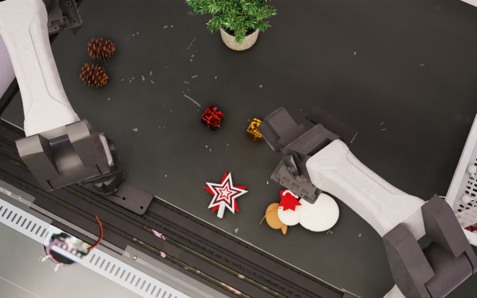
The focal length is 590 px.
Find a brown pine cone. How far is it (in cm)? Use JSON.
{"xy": [103, 78], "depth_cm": 122.2}
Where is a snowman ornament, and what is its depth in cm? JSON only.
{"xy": [275, 217], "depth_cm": 114.4}
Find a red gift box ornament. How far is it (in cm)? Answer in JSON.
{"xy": [209, 117], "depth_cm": 118.6}
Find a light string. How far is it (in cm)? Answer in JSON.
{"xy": [466, 199], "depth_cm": 115.5}
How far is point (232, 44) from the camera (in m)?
1.253
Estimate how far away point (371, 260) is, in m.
1.134
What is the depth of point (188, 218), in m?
1.178
